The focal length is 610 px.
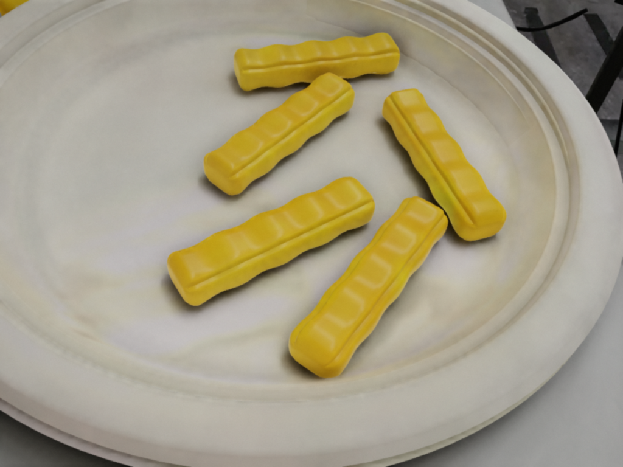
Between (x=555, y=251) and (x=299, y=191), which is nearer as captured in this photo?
(x=555, y=251)

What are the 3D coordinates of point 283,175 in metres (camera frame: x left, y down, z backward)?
(0.008, -0.016, -0.166)

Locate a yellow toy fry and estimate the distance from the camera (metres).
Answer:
(381,45), 0.190 metres

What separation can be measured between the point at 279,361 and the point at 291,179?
0.05 m

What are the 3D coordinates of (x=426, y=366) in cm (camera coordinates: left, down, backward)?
(-2.2, 2.6, -11.7)

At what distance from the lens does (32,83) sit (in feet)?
0.56

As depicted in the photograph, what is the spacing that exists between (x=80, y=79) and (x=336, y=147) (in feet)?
0.26

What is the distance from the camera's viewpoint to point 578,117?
6.40 inches

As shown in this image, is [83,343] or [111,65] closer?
[83,343]

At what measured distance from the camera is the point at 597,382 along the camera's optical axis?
0.448 ft

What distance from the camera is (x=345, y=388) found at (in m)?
0.11

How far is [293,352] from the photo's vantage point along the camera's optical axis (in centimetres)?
12.6

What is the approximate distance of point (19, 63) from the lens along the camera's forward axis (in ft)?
0.55

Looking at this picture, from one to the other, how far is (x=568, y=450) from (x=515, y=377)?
1.11 inches

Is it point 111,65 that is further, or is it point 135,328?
point 111,65

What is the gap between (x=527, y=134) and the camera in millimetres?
169

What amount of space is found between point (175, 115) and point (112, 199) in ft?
0.12

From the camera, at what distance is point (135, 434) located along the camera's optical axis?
0.10 metres
